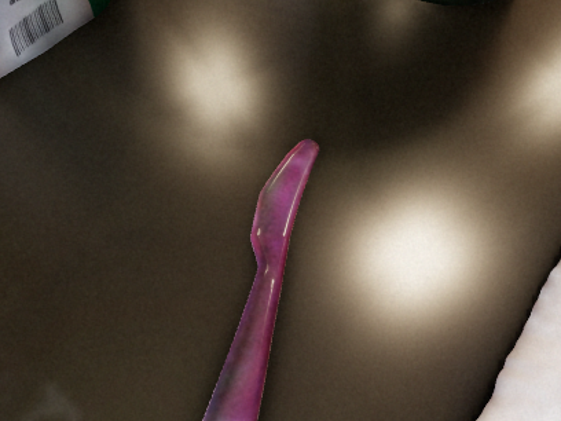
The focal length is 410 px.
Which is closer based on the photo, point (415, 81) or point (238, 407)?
point (238, 407)

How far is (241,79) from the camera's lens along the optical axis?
273 mm

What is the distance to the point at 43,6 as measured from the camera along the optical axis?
10.08 inches

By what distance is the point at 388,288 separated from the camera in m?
0.213

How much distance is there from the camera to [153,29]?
28.8cm

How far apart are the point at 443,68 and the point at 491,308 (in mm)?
172

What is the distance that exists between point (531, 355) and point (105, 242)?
21.7 centimetres

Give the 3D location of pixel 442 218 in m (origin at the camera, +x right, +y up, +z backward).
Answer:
(0.094, -0.004, -0.234)

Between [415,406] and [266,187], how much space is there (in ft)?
0.444

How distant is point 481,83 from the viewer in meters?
0.284

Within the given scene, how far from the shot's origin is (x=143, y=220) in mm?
224

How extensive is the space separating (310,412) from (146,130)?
0.180m

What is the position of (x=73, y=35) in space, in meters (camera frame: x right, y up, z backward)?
(-0.134, 0.114, -0.282)

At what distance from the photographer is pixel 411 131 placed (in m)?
0.261

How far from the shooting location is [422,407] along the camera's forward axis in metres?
0.187

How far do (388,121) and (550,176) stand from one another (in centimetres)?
10.9

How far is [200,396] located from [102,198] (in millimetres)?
116

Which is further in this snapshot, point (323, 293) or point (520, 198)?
point (520, 198)

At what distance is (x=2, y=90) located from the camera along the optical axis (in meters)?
0.258

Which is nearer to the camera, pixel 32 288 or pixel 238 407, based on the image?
pixel 238 407

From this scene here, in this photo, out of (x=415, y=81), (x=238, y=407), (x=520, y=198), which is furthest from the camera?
(x=415, y=81)

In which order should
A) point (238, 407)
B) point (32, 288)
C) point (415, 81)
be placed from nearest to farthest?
1. point (238, 407)
2. point (32, 288)
3. point (415, 81)

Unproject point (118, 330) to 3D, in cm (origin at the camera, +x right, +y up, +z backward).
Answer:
(-7.6, -5.7, -19.8)
